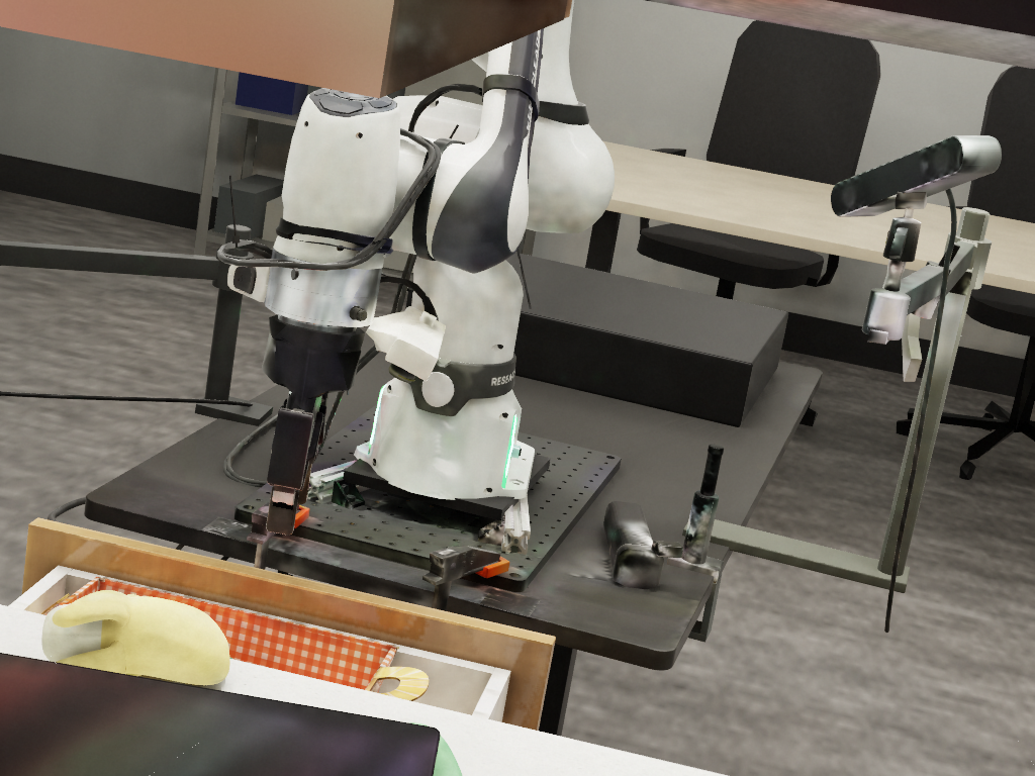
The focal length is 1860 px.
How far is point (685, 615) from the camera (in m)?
1.807
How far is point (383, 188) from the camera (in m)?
1.436
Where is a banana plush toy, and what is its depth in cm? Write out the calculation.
Pixel: (94, 629)
Endpoints: (44, 619), (229, 650)
Size in the image = sqrt((229 - 44)^2 + (650 - 619)^2) = 188 px
Actual size ≈ 12.3 cm
Depth = focal length * actual size / size in the image = 1860 * 12.3 / 188 = 121.7 cm
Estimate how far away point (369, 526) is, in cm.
186.3
